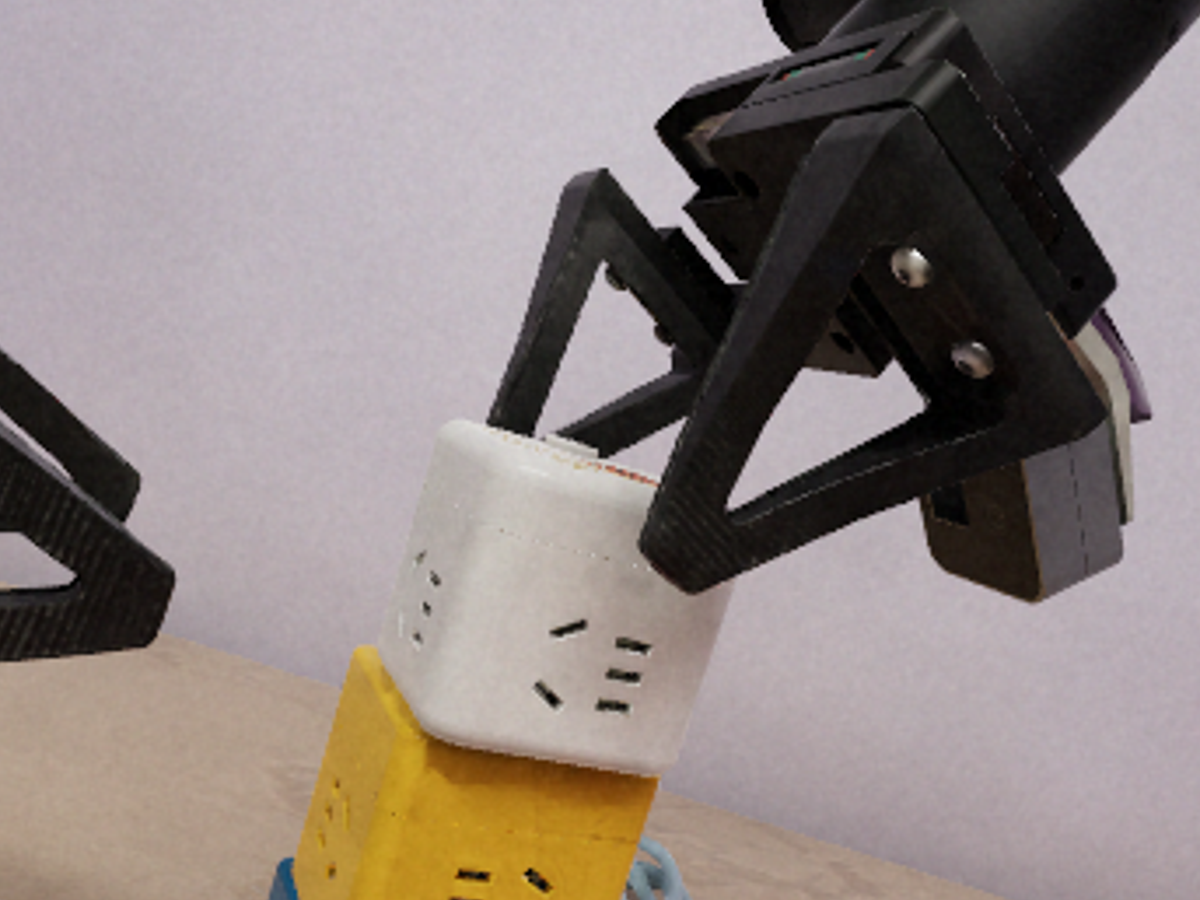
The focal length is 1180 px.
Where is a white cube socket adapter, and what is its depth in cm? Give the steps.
Location: (613, 646)
Edge pixels: (401, 560), (713, 649)
Size in the image = √((713 − 401)² + (649 − 560)²) = 324 px
Real size ≈ 6.9 cm
Distance from the camera = focal length × real size ÷ size in the image = 1180 × 6.9 ÷ 324 = 25.1 cm
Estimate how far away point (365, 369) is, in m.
0.758
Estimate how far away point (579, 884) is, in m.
0.251
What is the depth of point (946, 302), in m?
0.194
